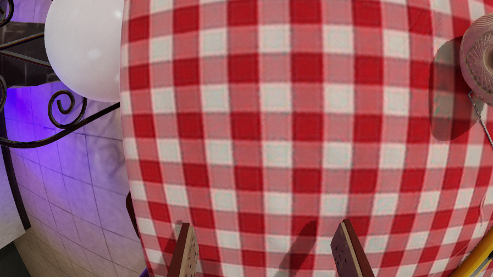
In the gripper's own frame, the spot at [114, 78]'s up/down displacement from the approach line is 0.05 m up.
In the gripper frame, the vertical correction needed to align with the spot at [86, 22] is 0.11 m up.
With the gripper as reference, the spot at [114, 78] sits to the left.
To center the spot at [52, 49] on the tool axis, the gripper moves 0.23 m left and 0.09 m up.
